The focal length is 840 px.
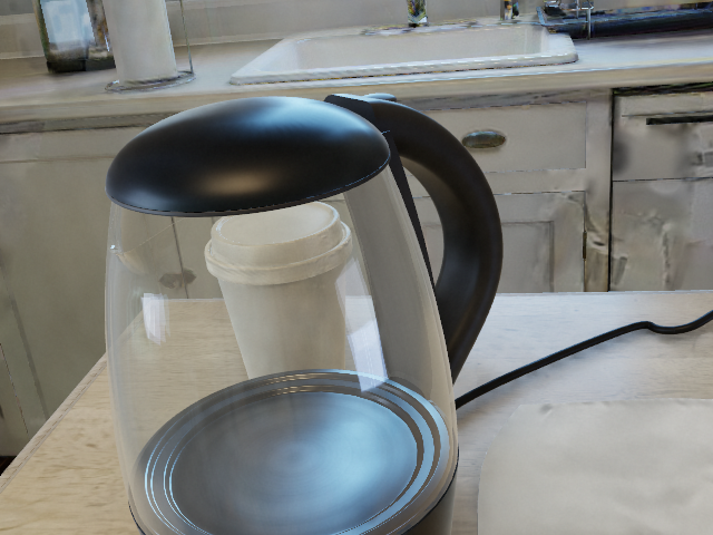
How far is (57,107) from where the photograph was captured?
155.0 cm

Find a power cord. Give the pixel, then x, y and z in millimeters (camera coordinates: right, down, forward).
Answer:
[541, 362], at (121, 62, 545)

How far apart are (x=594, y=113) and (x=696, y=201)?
242 millimetres

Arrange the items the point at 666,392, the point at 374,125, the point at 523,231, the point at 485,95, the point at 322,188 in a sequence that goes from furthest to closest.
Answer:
the point at 523,231
the point at 485,95
the point at 666,392
the point at 374,125
the point at 322,188

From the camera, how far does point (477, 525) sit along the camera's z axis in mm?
416

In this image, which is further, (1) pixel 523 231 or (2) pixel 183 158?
(1) pixel 523 231

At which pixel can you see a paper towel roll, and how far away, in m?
(145, 56), 1.573 m

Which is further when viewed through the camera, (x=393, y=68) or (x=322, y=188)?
(x=393, y=68)

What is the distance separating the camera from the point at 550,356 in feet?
1.80

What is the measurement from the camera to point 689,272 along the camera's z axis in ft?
5.02

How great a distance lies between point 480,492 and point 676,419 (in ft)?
0.37

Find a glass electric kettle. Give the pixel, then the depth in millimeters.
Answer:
(330, 351), 305 millimeters

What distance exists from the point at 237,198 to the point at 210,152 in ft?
0.08

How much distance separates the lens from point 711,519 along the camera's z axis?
1.297ft

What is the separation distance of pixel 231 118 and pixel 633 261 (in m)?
1.34

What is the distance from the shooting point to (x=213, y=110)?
13.08 inches

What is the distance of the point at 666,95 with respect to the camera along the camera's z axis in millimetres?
1402

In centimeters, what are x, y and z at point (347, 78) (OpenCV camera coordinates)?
(-1.7, -34.0, 150.7)

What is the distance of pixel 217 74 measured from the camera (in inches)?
66.03

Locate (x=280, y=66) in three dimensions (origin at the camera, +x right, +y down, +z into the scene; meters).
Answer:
(-0.159, -0.420, 1.749)
